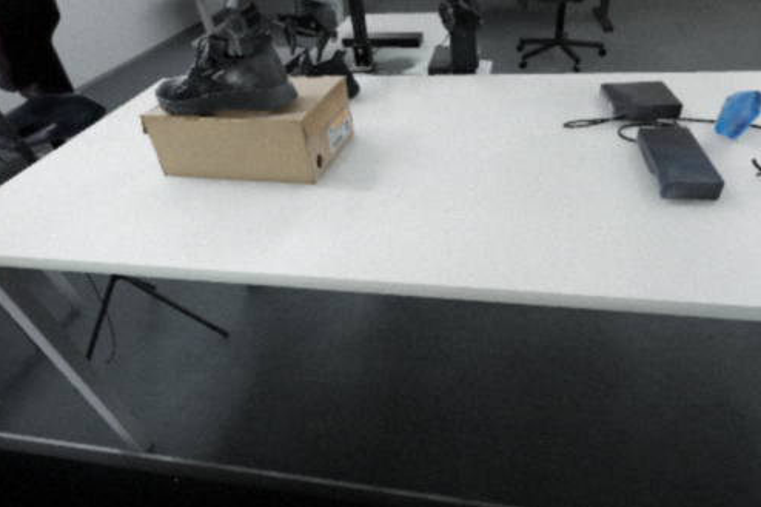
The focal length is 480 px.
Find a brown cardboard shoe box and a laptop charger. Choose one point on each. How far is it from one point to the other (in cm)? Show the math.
Brown cardboard shoe box: pixel (290, 145), depth ≈ 83.3 cm
Laptop charger: pixel (684, 162), depth ≈ 78.8 cm
Difference in the image plane ≈ 65.7 cm
Depth difference = 83.3 - 78.8 = 4.5 cm
Total distance = √(difference in the image plane² + depth difference²) = √(65.7² + 4.5²) = 65.9 cm
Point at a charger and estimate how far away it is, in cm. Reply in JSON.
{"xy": [663, 105], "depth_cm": 96.0}
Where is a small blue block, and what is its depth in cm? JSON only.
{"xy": [741, 116], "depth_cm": 85.2}
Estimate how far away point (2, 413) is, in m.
1.447
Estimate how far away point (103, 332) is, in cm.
167.9
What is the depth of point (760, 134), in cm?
90.3
